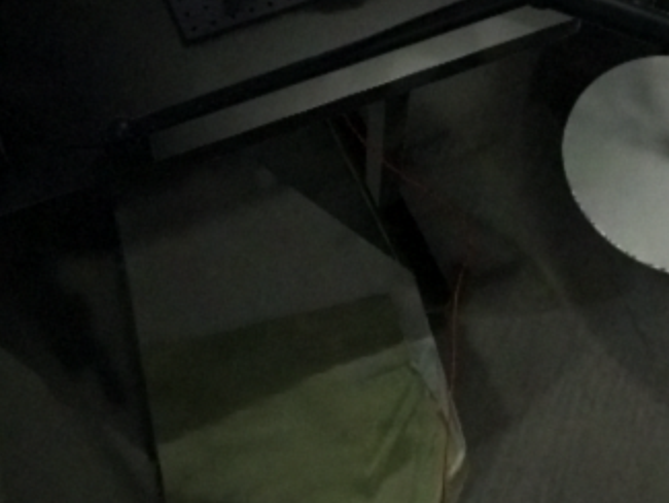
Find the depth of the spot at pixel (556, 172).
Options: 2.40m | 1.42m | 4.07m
2.40m
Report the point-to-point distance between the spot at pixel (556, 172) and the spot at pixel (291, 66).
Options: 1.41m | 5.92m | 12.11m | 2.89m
1.41m
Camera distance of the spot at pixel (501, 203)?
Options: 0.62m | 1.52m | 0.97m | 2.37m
2.37m
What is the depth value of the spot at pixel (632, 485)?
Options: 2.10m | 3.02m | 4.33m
2.10m
